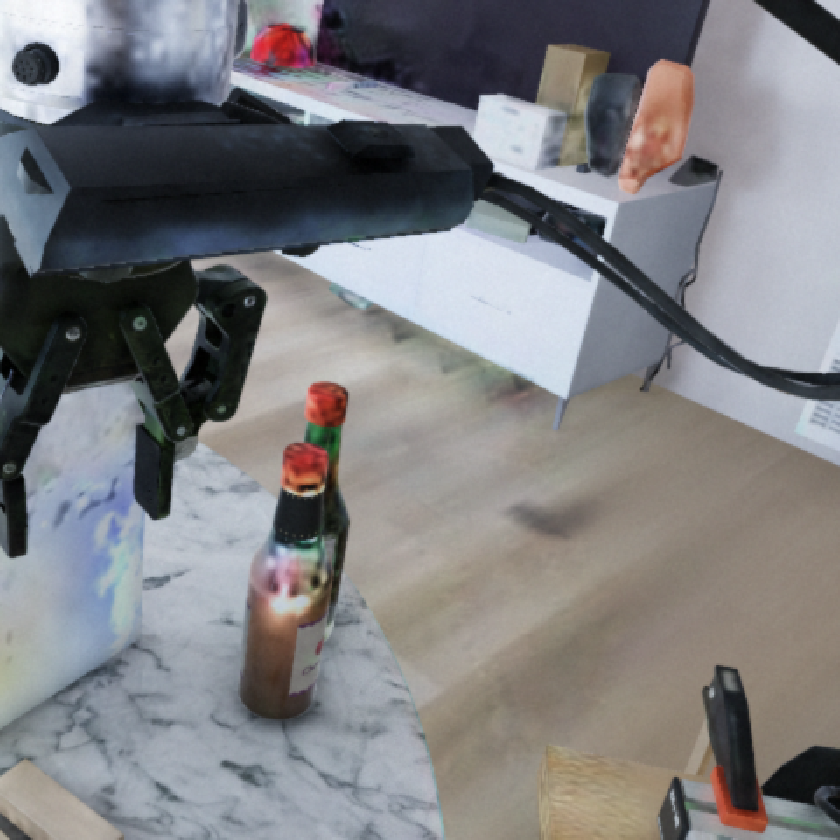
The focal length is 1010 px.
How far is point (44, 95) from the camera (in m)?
0.287
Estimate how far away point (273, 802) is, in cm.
55.9
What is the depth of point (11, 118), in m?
0.308
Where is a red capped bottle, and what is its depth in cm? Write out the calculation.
Location: (300, 576)
Edges: (245, 599), (328, 609)
Span in the image = √((328 − 245)² + (609 − 599)²) = 84 px
Real span ≈ 4.9 cm
Distance = focal length × real span ÷ span in the image = 1010 × 4.9 ÷ 84 = 58.9 cm
